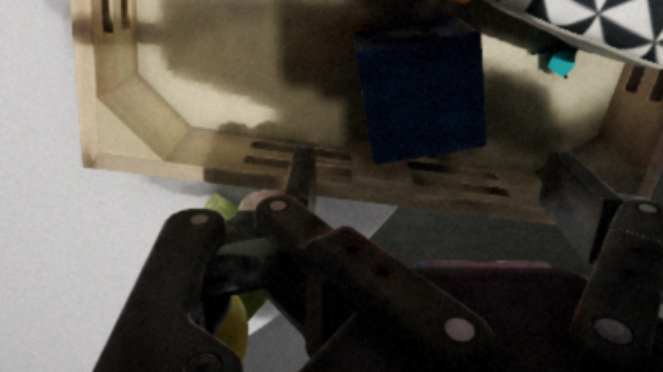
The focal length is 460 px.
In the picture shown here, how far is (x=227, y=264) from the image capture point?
0.12m

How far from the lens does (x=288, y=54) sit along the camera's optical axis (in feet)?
0.81

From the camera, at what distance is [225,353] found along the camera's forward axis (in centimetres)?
7.8

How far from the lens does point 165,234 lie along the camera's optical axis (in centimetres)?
10.8

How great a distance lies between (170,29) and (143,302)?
0.632 ft

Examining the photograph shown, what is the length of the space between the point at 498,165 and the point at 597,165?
53 millimetres

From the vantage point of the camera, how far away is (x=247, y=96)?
0.26m

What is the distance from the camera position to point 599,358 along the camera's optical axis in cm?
7.4

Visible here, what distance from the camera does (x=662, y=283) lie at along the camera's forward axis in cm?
8.8

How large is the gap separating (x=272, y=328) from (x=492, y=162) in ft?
3.43

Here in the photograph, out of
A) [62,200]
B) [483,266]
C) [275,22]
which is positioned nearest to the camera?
[483,266]

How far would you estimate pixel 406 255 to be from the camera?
121.8 centimetres

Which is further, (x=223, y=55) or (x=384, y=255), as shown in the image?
(x=223, y=55)

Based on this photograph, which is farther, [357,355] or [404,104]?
[404,104]

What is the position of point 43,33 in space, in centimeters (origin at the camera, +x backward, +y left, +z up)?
(-25.1, 15.4, 8.2)

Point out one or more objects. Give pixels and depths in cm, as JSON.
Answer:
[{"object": "blue cube", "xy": [404, 71], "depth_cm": 20.3}]

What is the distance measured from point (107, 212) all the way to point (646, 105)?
316 millimetres

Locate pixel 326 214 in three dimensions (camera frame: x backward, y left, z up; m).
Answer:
(-0.301, 0.003, -0.017)
